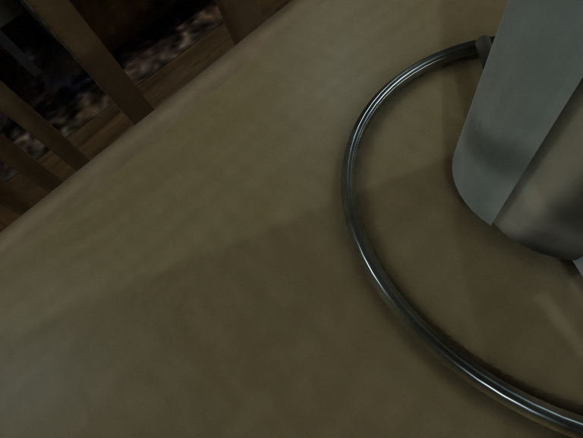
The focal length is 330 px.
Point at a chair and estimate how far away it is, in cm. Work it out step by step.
Position in the image: (102, 65)
Edges: (79, 63), (102, 42)
Apparent size = sqrt((102 - 79)**2 + (63 - 42)**2) = 31 px
True size ~ 3.5 cm
Distance from the camera = focal length * true size / apparent size = 330 * 3.5 / 31 = 37.3 cm
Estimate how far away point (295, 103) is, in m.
0.142
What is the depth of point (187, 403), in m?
0.095
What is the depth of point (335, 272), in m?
0.104
